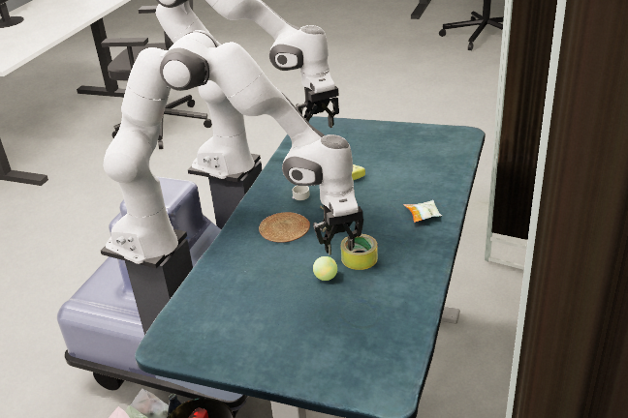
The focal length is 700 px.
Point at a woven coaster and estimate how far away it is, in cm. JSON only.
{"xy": [275, 229], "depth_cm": 212.4}
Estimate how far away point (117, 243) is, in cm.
207.5
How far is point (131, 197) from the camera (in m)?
1.96
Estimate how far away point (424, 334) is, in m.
1.70
